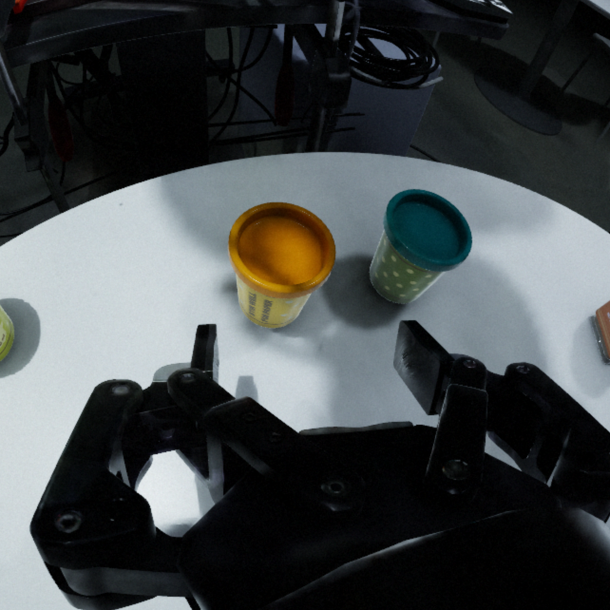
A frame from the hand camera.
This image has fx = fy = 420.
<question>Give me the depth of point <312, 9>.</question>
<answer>Around 25.1 centimeters.</answer>
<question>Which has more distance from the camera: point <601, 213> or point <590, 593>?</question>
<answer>Point <601, 213>.</answer>
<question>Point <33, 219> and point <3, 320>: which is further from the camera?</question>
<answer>Point <33, 219>.</answer>
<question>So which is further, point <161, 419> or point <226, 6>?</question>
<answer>Point <226, 6>.</answer>
